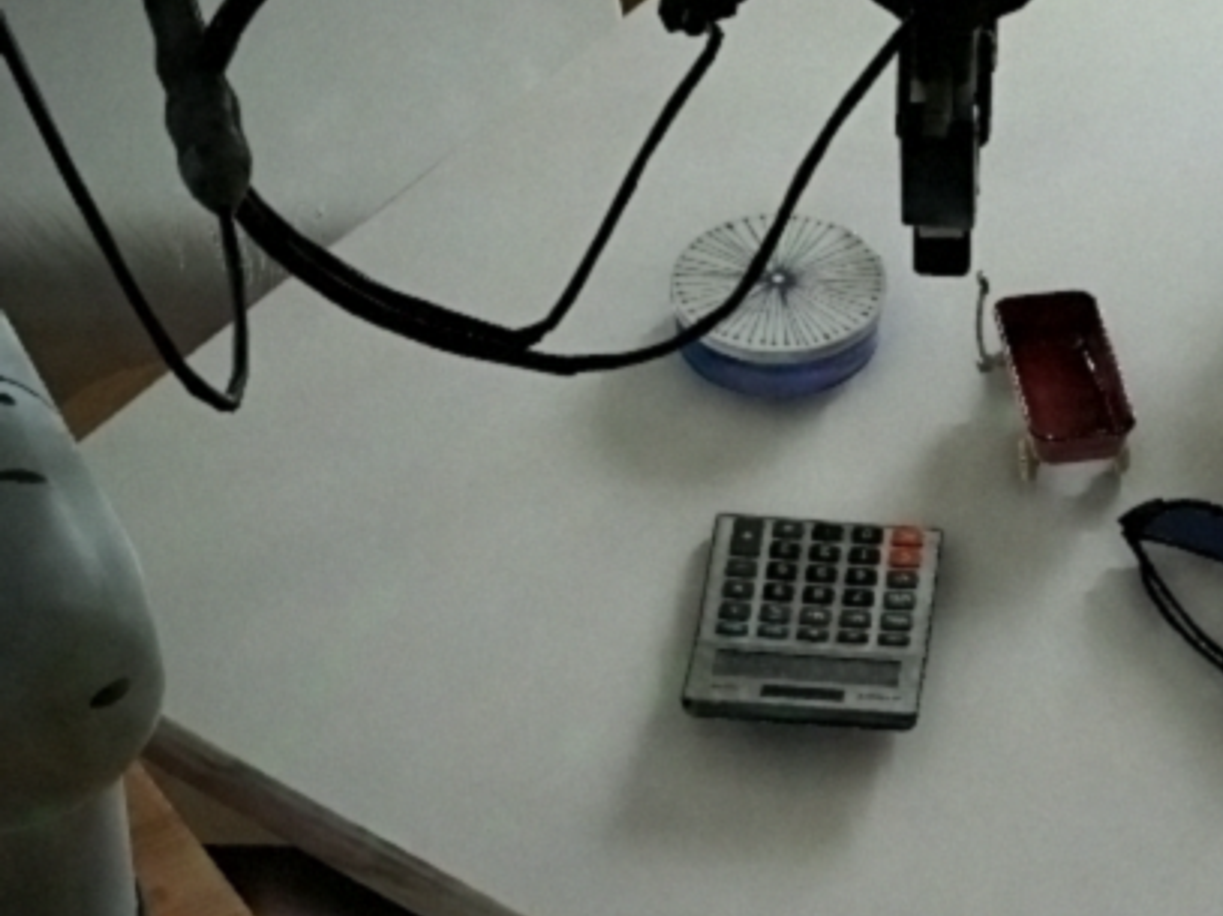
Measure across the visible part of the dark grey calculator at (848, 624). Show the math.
Actual size: about 10.2 cm
Endpoints: (700, 614), (930, 630)
Size in pixels = sqrt((930 - 700)^2 + (630 - 614)^2) = 231 px
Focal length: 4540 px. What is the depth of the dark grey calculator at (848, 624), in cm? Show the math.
Distance = focal length * actual size / size in pixels = 4540 * 10.2 / 231 = 200.5 cm
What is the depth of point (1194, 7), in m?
2.363
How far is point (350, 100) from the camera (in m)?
2.587
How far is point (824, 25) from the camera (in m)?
2.336
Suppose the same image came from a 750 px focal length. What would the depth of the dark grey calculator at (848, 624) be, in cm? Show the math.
Distance = focal length * actual size / size in pixels = 750 * 10.2 / 231 = 33.1 cm
